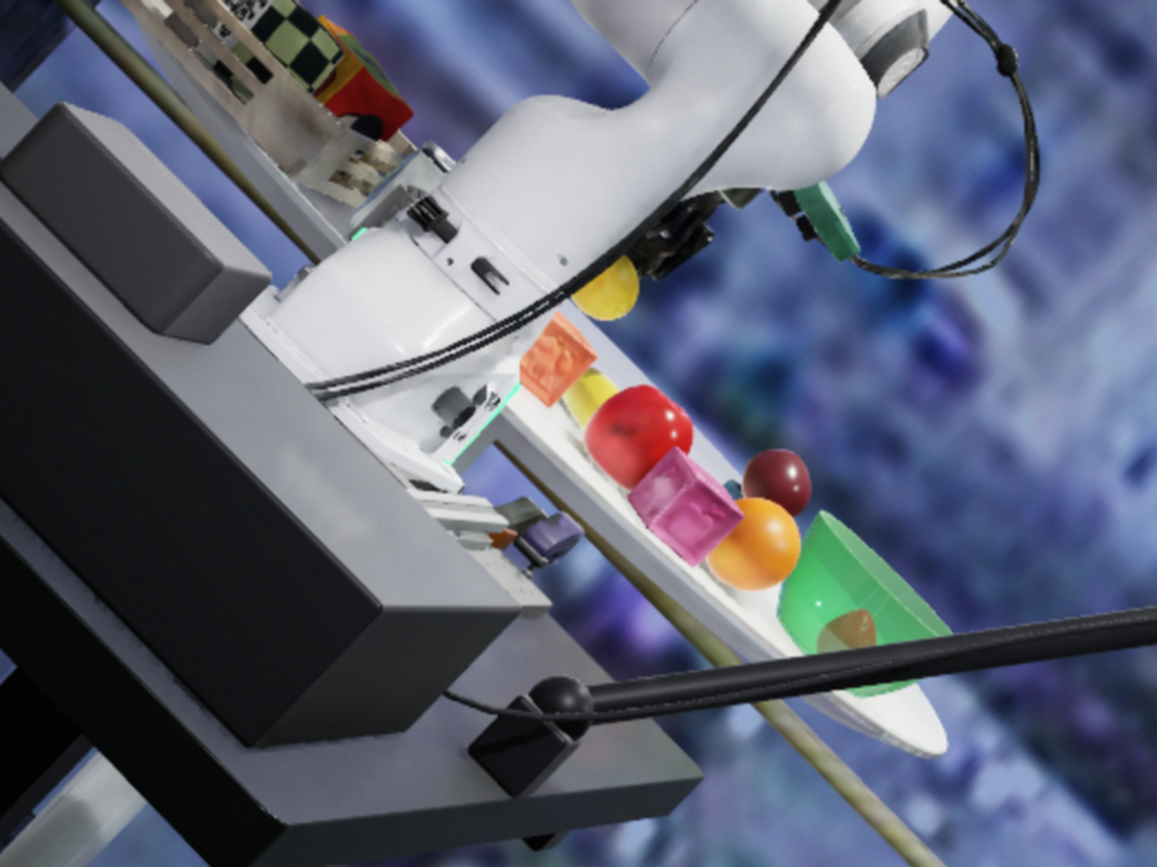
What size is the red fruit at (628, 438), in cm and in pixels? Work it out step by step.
True size ≈ 7.4 cm
Edge pixels: (593, 462), (678, 406)
Apparent size = √((678 − 593)² + (462 − 406)²) = 102 px
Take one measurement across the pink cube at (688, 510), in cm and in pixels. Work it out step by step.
True size ≈ 7.3 cm
Edge pixels: (650, 472), (719, 541)
Apparent size = √((719 − 650)² + (541 − 472)²) = 98 px
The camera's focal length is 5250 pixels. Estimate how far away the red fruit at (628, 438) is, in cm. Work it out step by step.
Depth = focal length × true size ÷ apparent size = 5250 × 7.4 ÷ 102 = 380.9 cm
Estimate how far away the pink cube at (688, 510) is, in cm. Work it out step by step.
Depth = focal length × true size ÷ apparent size = 5250 × 7.3 ÷ 98 = 391.1 cm
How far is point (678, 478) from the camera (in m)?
3.769
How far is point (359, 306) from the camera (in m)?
3.285
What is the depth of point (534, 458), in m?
3.730
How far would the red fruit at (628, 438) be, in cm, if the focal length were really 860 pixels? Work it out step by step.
Depth = focal length × true size ÷ apparent size = 860 × 7.4 ÷ 102 = 62.4 cm
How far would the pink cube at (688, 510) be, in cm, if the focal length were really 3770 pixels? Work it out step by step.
Depth = focal length × true size ÷ apparent size = 3770 × 7.3 ÷ 98 = 280.8 cm
